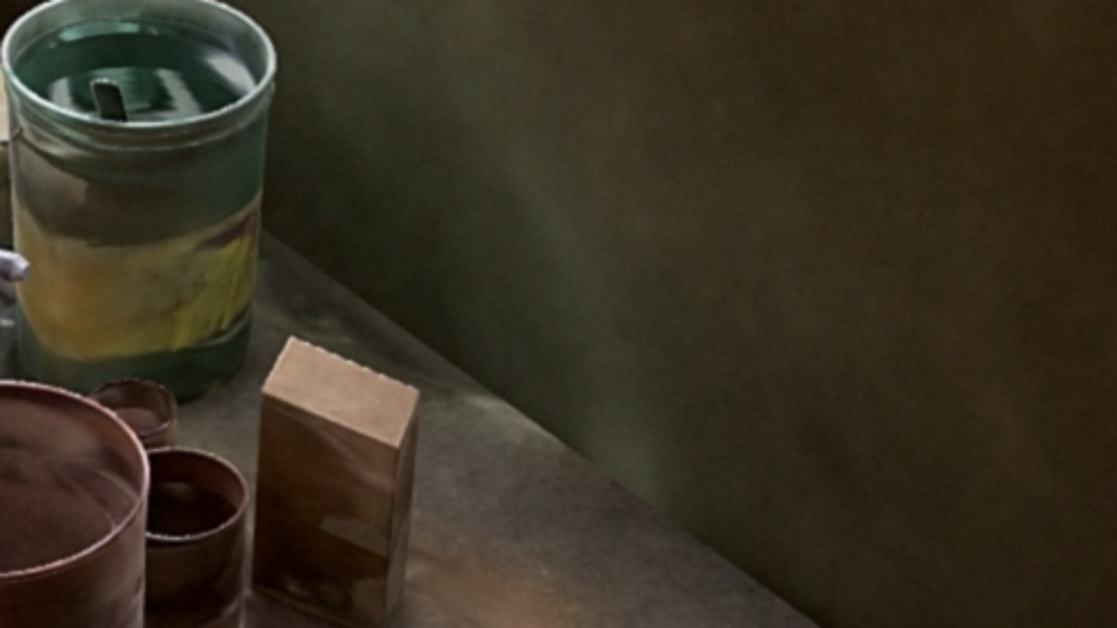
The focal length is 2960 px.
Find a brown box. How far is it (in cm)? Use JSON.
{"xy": [354, 429], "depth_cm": 169.4}
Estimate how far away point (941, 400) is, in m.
1.70
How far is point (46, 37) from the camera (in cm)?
194.0
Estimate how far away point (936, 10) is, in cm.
160.6
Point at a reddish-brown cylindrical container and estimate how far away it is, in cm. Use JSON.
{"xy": [1, 590], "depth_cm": 153.0}
